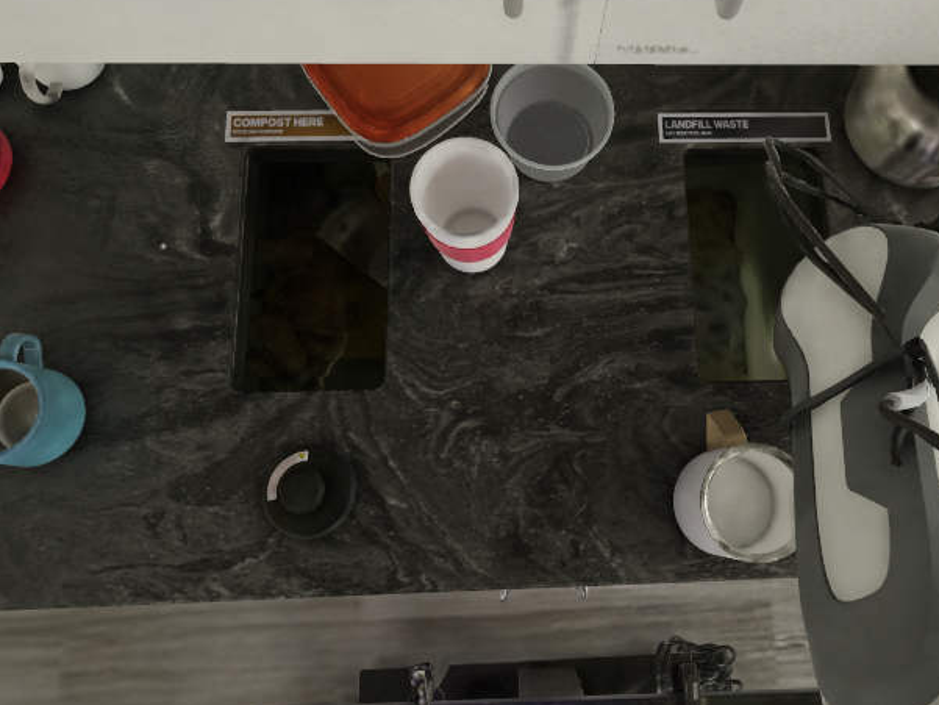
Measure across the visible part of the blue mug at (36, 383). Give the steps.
Real size ≈ 10.9 cm
Opposite edges: (36, 338), (36, 465)
Size in the image = 465 - 338 = 127 px
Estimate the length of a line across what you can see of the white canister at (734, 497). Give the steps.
Real size ≈ 11.6 cm
Opposite edges: (734, 419), (734, 559)
Size in the image = 559 - 419 = 140 px
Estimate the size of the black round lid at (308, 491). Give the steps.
Real size ≈ 8.1 cm
Opposite edges: (276, 459), (340, 523)
Size in the image = √((340 - 276)² + (523 - 459)²) = 91 px
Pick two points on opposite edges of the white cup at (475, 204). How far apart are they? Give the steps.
Real size ≈ 8.5 cm
Opposite edges: (412, 204), (517, 204)
Size in the image = 517 - 412 = 105 px
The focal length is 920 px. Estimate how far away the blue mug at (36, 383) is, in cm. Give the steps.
Depth = focal length × real size / size in the image = 920 × 10.9 / 127 = 79.0 cm
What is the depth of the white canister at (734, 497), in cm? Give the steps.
Depth = focal length × real size / size in the image = 920 × 11.6 / 140 = 76.2 cm
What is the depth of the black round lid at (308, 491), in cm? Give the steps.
Depth = focal length × real size / size in the image = 920 × 8.1 / 91 = 81.9 cm
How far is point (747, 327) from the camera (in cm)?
154.9
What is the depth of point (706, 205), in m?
1.589
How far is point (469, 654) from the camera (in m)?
1.597
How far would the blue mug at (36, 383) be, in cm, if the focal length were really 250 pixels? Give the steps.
Depth = focal length × real size / size in the image = 250 × 10.9 / 127 = 21.5 cm
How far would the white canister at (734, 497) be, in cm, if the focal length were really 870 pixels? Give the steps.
Depth = focal length × real size / size in the image = 870 × 11.6 / 140 = 72.1 cm
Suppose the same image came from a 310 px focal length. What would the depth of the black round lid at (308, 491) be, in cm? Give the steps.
Depth = focal length × real size / size in the image = 310 × 8.1 / 91 = 27.6 cm
